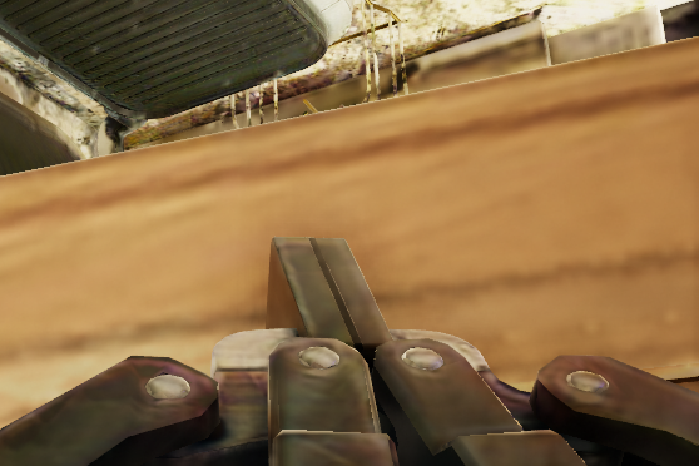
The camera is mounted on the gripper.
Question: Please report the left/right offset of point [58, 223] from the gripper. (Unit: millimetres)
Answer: Left 41 millimetres

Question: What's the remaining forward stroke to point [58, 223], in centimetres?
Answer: Around 4.4 centimetres

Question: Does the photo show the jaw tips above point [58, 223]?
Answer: No

